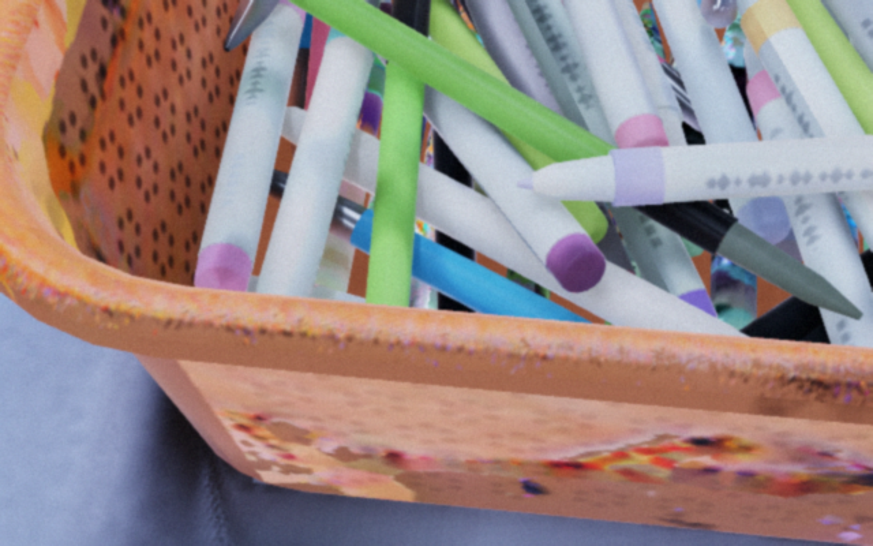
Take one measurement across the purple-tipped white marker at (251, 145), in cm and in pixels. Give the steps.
Real span ~ 1.0 cm
Endpoints: (226, 140), (276, 151)
Span in the image = sqrt((276 - 226)**2 + (151 - 140)**2) = 51 px
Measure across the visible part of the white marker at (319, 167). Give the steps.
Real span ~ 1.1 cm
Endpoints: (293, 160), (343, 174)
Span in the image = sqrt((343 - 293)**2 + (174 - 160)**2) = 52 px
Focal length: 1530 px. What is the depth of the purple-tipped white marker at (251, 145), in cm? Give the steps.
Distance = focal length * real span / span in the image = 1530 * 1.0 / 51 = 30.0 cm
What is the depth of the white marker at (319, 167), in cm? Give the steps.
Distance = focal length * real span / span in the image = 1530 * 1.1 / 52 = 32.4 cm
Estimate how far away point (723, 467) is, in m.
0.26
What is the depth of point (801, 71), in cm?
32.3
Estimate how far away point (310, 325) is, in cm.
21.4
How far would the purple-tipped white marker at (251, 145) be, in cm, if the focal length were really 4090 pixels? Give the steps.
Distance = focal length * real span / span in the image = 4090 * 1.0 / 51 = 80.2 cm
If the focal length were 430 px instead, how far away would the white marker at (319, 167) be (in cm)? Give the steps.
Distance = focal length * real span / span in the image = 430 * 1.1 / 52 = 9.1 cm
